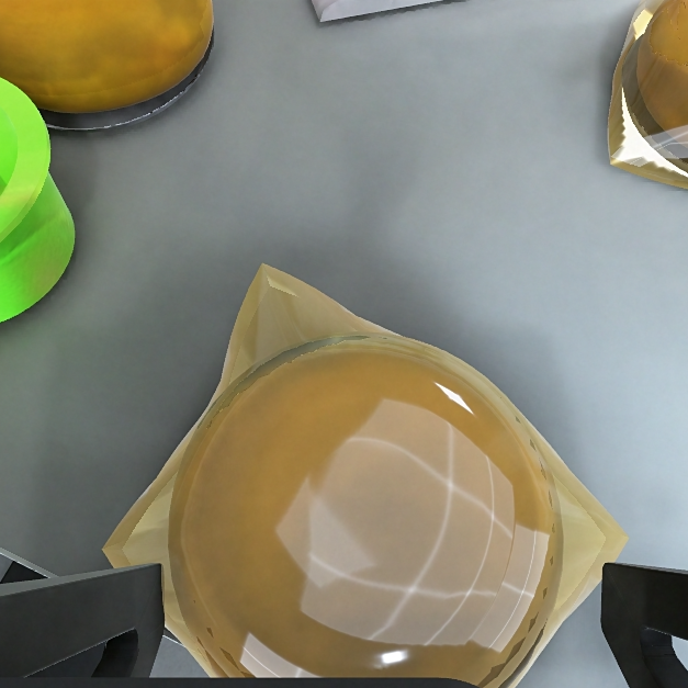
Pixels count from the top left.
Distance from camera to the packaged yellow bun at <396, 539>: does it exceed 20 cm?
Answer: no
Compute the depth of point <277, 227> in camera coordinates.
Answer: Relative to the camera, point <277, 227> sits at a depth of 18 cm.
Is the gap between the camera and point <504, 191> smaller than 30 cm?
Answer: yes
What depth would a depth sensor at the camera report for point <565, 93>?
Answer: Measured from the camera, point <565, 93> is 20 cm away.
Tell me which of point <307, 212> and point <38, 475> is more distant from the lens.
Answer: Of point <307, 212> and point <38, 475>, the more remote from the camera is point <307, 212>.
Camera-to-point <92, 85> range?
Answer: The estimated depth of point <92, 85> from the camera is 17 cm.
